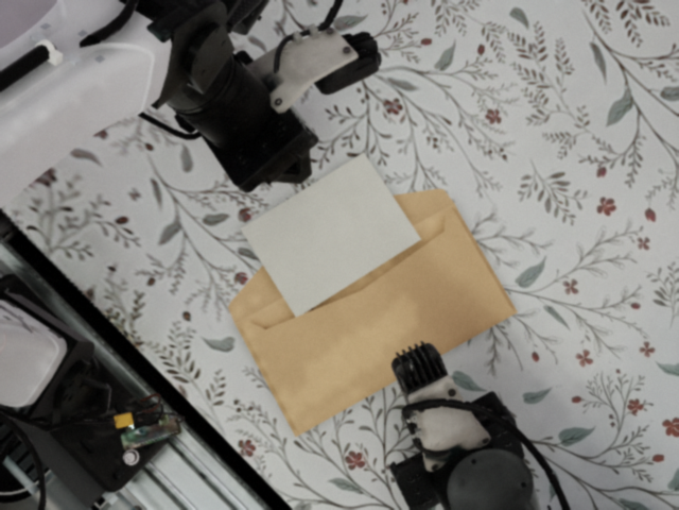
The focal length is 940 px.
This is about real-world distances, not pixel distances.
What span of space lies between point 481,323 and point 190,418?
11.36 inches

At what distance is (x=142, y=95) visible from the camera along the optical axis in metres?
0.522

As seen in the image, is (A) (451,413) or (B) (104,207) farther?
(B) (104,207)

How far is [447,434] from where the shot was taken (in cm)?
69.2

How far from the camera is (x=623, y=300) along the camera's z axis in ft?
2.700

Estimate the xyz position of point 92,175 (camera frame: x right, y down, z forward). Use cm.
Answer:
(-22.1, -7.1, 84.4)

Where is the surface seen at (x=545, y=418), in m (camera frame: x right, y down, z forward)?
(0.176, 0.139, 0.806)

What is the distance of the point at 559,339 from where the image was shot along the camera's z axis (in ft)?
2.682

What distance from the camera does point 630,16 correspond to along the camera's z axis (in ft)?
2.843

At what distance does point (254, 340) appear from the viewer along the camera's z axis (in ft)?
2.670

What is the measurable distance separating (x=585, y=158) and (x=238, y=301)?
0.334 m

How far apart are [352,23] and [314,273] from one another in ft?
0.770

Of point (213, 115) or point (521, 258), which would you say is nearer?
point (213, 115)

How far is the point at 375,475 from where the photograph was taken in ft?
2.622

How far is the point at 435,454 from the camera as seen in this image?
27.31 inches

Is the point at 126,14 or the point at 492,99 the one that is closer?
the point at 126,14

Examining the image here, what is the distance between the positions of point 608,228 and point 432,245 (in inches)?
6.19
